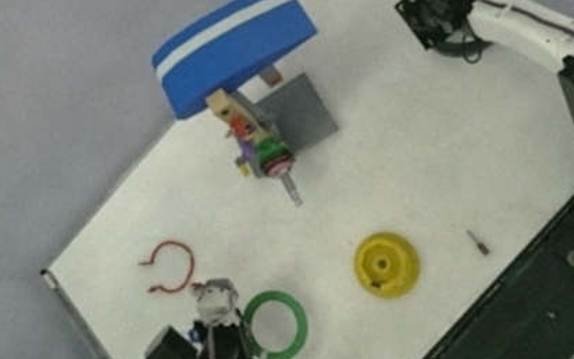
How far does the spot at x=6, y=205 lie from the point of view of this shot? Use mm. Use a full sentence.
The camera's distance to the spot at x=6, y=205 comes out to 1014 mm.
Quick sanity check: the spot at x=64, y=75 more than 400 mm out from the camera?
yes
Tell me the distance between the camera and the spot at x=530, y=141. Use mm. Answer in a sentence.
In this image, the depth of the spot at x=530, y=141 is roughly 972 mm.
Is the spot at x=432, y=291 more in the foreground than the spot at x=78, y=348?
yes
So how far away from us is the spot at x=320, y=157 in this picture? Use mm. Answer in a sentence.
From where the picture was taken, the spot at x=320, y=157 is about 1080 mm away.
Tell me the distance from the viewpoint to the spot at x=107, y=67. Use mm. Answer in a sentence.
The distance from the camera to the spot at x=107, y=67 is 959 mm.
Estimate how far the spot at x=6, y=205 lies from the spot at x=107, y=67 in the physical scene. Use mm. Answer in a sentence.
The spot at x=107, y=67 and the spot at x=6, y=205 are 349 mm apart.
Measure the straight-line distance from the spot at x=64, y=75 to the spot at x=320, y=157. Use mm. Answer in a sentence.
The direct distance between the spot at x=64, y=75 and the spot at x=320, y=157 works out to 519 mm.
